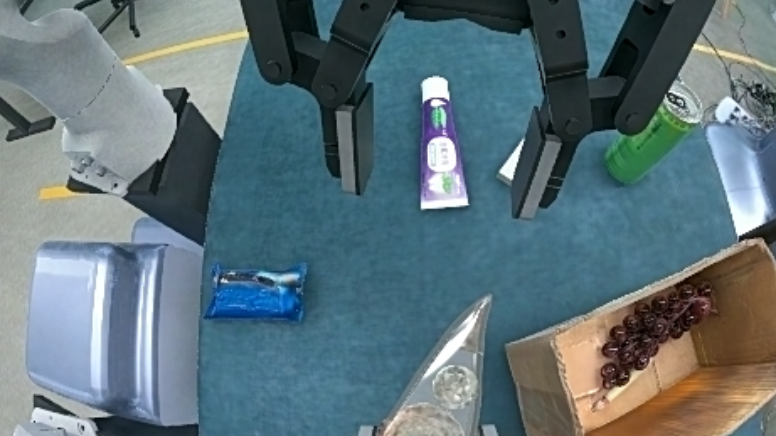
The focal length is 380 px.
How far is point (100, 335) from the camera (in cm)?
31.9
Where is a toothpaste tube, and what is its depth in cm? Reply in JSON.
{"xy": [441, 179], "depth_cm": 41.3}
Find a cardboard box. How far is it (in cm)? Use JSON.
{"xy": [716, 362], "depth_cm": 29.9}
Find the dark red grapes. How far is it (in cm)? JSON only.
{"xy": [692, 313], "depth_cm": 30.3}
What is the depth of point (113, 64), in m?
0.32
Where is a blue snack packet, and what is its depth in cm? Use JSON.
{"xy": [263, 297], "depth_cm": 33.4}
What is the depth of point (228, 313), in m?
0.34
